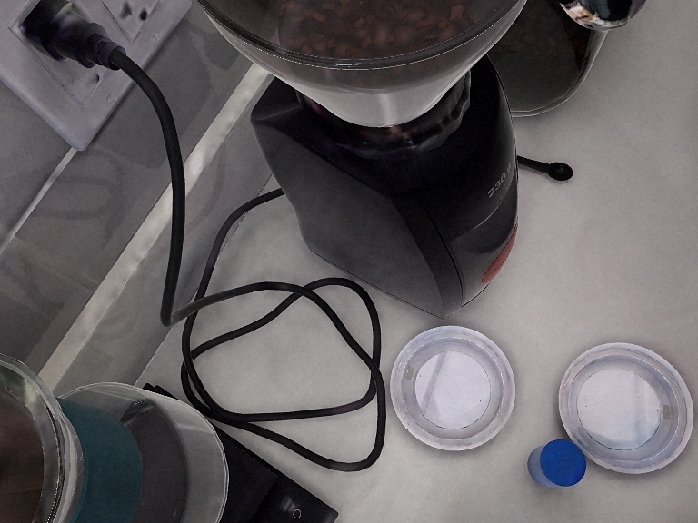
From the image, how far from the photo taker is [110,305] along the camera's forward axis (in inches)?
17.77

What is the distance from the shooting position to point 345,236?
44.0 centimetres

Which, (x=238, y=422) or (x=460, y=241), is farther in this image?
(x=238, y=422)

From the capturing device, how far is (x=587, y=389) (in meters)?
0.490

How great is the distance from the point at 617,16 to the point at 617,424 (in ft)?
0.961

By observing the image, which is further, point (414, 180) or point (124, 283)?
point (124, 283)

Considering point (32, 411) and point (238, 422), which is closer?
point (32, 411)

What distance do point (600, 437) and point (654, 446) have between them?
39mm

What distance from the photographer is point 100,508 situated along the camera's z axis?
32.9cm

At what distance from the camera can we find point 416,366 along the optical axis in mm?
513

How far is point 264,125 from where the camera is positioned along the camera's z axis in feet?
1.124

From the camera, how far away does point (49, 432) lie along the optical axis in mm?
282

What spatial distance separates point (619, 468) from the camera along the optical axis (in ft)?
1.500

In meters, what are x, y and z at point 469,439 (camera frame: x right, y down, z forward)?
(0.090, 0.133, 0.480)

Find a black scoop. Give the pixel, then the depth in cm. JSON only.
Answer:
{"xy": [561, 172], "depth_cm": 54.9}

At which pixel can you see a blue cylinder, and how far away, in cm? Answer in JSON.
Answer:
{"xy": [566, 472], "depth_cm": 42.0}

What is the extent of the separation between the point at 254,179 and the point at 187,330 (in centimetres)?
14.3

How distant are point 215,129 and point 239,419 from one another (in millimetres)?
224

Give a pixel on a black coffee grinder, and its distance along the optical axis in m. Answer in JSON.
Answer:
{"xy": [375, 151], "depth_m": 0.327}

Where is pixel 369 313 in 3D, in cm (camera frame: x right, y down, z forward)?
(1.7, 4.3, 52.5)

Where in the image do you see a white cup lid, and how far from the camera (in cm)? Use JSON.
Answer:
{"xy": [463, 365], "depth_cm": 50.7}
